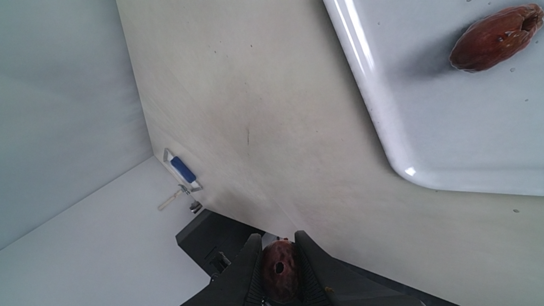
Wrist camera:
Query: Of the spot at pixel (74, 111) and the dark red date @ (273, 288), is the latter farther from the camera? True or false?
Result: False
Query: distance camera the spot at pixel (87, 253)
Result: About 133.7 centimeters from the camera.
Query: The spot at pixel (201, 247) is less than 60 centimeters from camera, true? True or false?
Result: False
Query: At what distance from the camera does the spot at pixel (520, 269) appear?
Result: It's about 16.1 centimeters away.
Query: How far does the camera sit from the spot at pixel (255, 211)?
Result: Depth: 61.6 centimeters.
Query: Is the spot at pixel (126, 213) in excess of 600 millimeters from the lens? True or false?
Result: True
